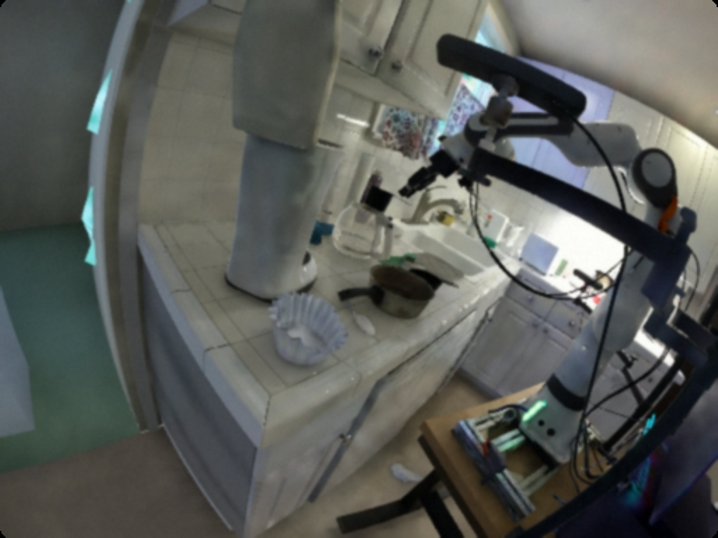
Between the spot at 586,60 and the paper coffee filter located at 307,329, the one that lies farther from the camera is the spot at 586,60.
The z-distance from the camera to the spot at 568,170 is 63.8 inches.
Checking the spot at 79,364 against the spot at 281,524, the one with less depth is the spot at 281,524.
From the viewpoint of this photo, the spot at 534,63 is 62.6 inches away.
